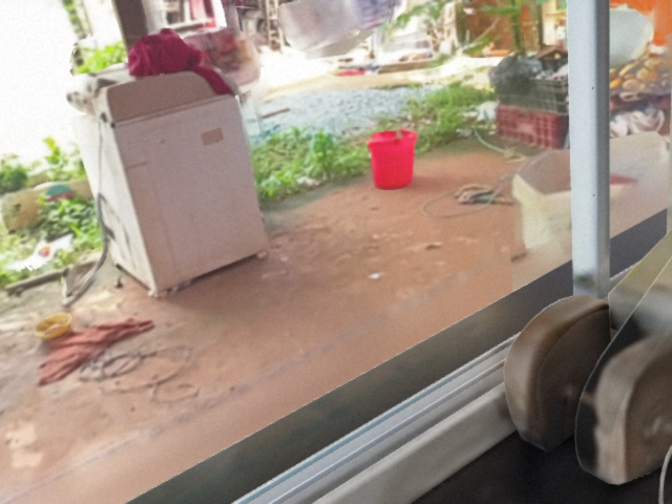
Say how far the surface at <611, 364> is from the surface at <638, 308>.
Around 0.027 meters, point to point.

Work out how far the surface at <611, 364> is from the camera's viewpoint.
Roughly 0.274 meters from the viewpoint.

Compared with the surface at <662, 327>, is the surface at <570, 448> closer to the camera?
no

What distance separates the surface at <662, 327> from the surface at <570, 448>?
My estimate is 0.076 meters.

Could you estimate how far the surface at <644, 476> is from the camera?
The camera is 0.296 meters from the surface at <644, 476>.

